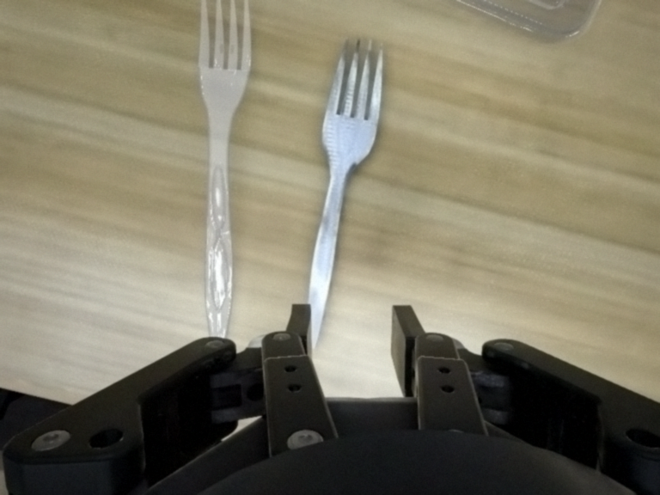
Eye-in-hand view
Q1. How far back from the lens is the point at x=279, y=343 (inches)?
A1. 5 inches

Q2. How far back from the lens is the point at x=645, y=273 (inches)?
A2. 9 inches

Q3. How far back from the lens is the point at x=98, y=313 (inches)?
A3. 9 inches

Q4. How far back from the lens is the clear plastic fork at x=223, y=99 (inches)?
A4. 8 inches

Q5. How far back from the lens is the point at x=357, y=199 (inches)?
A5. 9 inches

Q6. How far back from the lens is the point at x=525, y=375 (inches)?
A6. 4 inches

